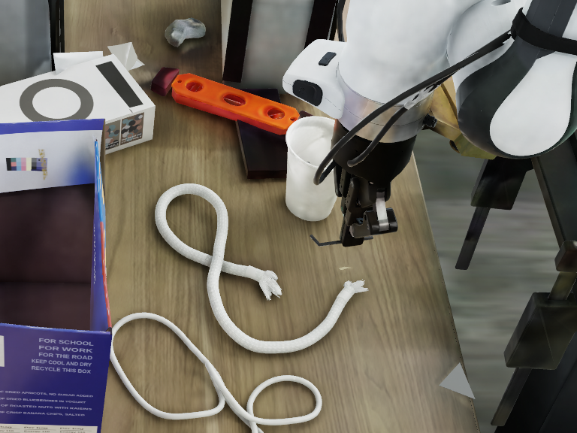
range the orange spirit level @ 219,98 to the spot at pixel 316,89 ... 0.5 m
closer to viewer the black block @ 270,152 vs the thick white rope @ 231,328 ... The thick white rope
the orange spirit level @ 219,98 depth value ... 1.5 m
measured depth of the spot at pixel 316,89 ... 1.0 m
